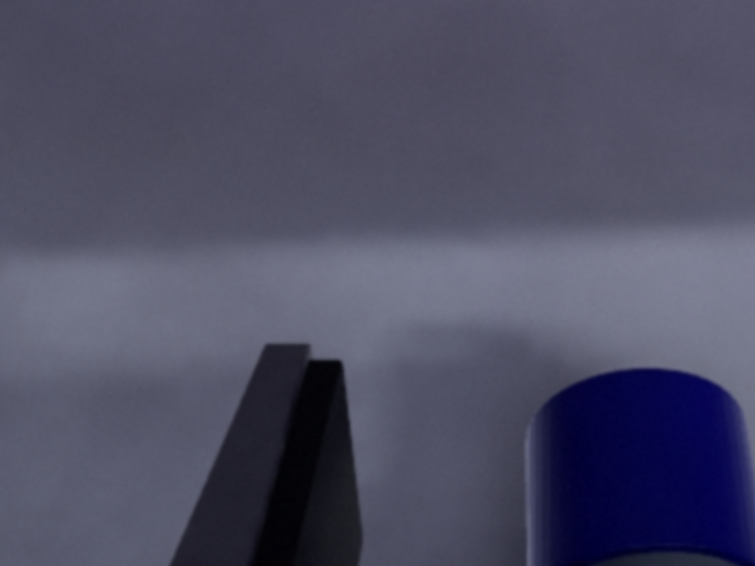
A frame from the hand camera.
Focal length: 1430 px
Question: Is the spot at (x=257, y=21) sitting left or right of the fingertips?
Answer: left

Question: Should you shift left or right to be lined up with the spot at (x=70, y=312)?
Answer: left

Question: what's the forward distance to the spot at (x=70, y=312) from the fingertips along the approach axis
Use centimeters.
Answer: about 14 centimeters

